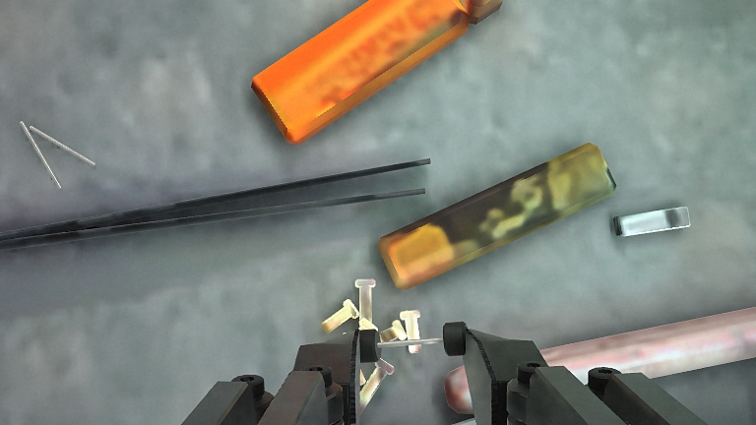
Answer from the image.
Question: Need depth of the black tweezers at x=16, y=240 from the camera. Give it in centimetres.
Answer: I'd say 26.6 cm.

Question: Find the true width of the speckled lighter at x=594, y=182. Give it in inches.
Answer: Somewhere near 0.7 in.

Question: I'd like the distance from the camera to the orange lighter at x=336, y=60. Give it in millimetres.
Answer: Maybe 269 mm.

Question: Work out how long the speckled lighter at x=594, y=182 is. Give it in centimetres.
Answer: Around 7.4 cm long.

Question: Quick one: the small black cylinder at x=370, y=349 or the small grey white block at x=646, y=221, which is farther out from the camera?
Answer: The farther one is the small grey white block.

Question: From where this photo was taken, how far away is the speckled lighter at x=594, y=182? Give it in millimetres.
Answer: The speckled lighter at x=594, y=182 sits about 267 mm away.

